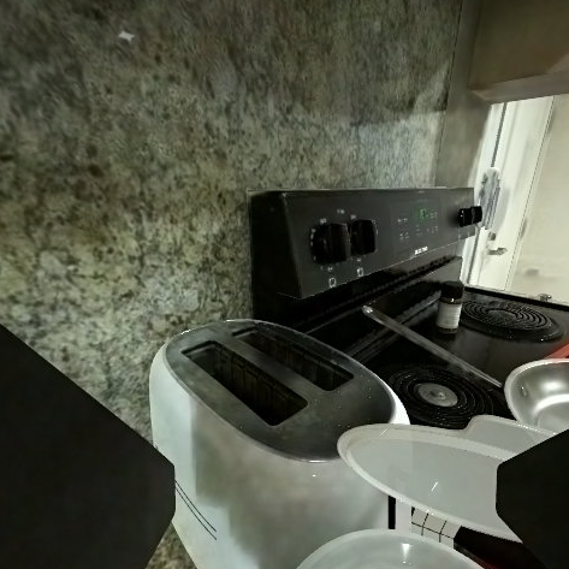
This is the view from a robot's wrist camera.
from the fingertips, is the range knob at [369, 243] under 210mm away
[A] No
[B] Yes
A
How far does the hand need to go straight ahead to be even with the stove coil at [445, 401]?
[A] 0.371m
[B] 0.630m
A
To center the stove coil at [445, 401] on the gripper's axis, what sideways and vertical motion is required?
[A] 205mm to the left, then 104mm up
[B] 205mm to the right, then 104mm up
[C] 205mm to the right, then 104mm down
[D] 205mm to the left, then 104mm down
C
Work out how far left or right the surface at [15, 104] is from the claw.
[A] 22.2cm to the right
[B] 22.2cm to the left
B
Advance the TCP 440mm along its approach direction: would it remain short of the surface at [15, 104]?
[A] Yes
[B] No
B
